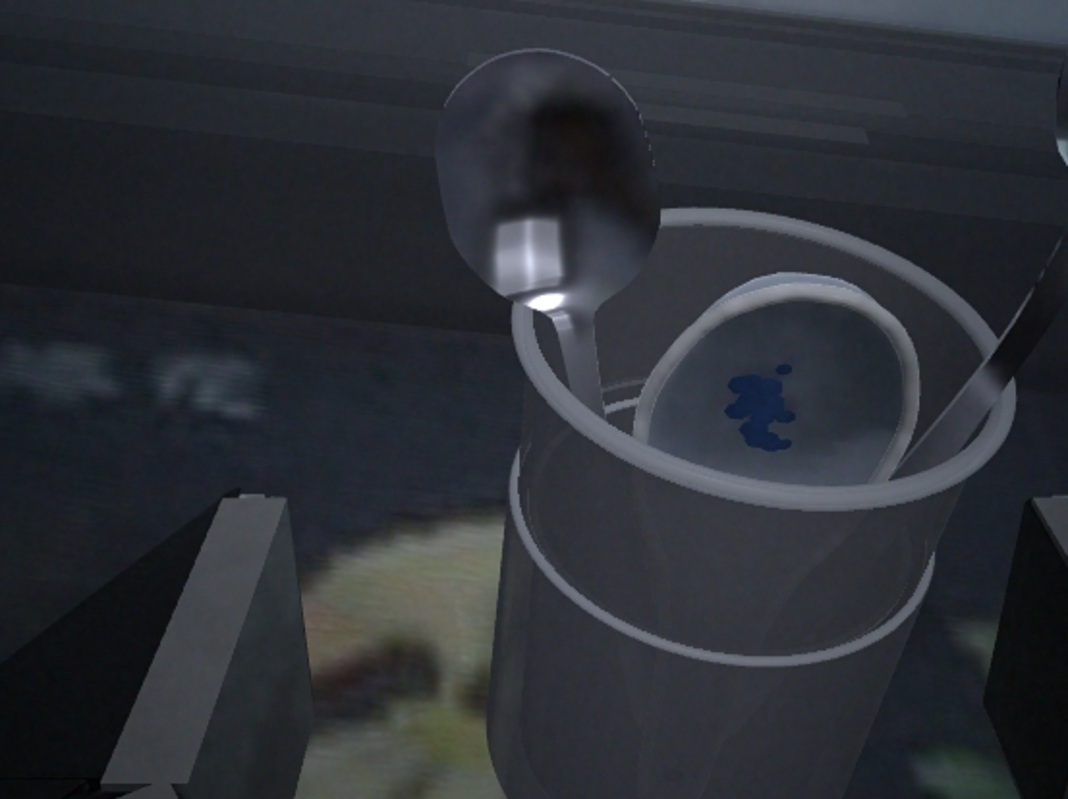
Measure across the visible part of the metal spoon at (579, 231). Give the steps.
Actual size ≈ 3.1 cm
Opposite edges: (462, 255), (660, 215)
Size in the image = √((660 - 462)² + (255 - 215)²) = 202 px
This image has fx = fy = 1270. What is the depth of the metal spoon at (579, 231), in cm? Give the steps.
Distance = focal length × actual size / size in the image = 1270 × 3.1 / 202 = 19.5 cm
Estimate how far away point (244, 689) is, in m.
0.10
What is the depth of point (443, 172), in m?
0.18
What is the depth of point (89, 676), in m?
0.10
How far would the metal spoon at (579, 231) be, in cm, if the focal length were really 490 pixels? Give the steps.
Distance = focal length × actual size / size in the image = 490 × 3.1 / 202 = 7.5 cm
